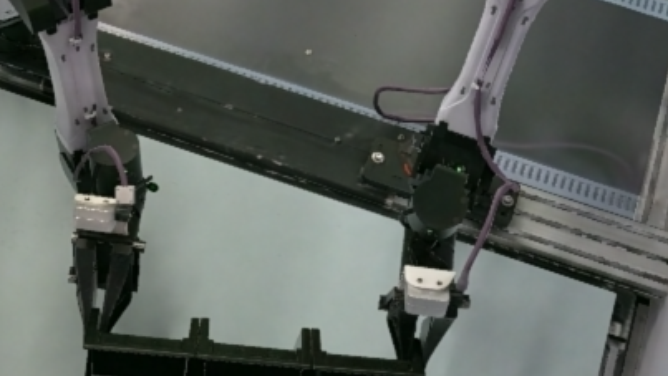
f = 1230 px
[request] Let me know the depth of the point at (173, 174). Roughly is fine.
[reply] about 160 cm
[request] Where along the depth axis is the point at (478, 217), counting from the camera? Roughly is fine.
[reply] about 161 cm
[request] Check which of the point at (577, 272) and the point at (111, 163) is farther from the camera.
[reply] the point at (577, 272)
